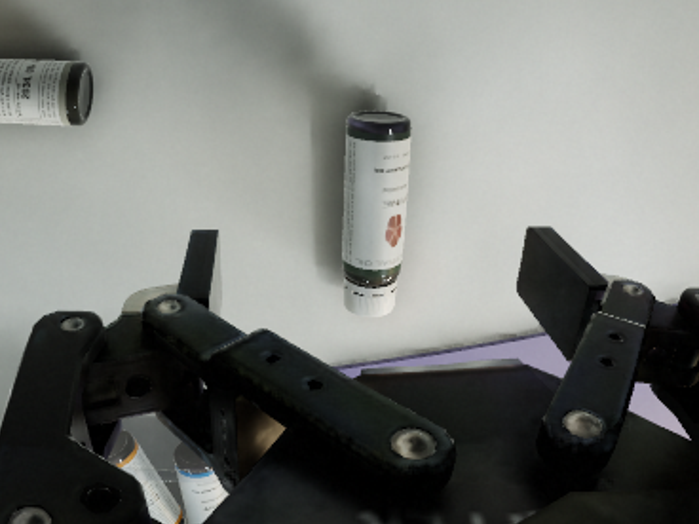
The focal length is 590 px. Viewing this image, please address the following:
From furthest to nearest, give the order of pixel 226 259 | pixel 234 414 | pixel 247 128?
pixel 226 259 > pixel 247 128 > pixel 234 414

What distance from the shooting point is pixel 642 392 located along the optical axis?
31.1 centimetres

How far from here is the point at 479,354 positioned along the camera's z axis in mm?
276

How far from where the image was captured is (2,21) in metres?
0.184

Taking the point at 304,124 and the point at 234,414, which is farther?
the point at 304,124

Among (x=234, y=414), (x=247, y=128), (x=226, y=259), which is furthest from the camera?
(x=226, y=259)

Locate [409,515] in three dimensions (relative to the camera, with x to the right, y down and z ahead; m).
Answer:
(0.008, 0.033, 0.073)

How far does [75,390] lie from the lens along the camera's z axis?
0.086 m

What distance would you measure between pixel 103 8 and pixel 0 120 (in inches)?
2.21

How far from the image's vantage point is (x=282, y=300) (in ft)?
0.829

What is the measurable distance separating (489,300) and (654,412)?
15.1 cm

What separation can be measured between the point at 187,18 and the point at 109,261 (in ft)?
0.344

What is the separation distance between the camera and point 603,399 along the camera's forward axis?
0.279 ft

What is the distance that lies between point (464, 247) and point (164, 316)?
0.170 m

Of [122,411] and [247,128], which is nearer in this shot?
[122,411]

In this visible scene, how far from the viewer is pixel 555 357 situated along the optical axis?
0.286 metres

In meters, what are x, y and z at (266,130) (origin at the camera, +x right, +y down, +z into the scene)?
(-0.031, -0.050, 0.219)

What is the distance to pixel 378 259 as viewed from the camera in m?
0.223

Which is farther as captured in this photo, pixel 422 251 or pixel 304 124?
pixel 422 251

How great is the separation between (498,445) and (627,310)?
0.167 ft

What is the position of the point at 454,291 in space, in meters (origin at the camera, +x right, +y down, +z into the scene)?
(0.047, 0.013, 0.263)

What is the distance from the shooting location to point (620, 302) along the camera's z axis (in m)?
0.120

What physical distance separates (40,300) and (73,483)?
0.642 feet
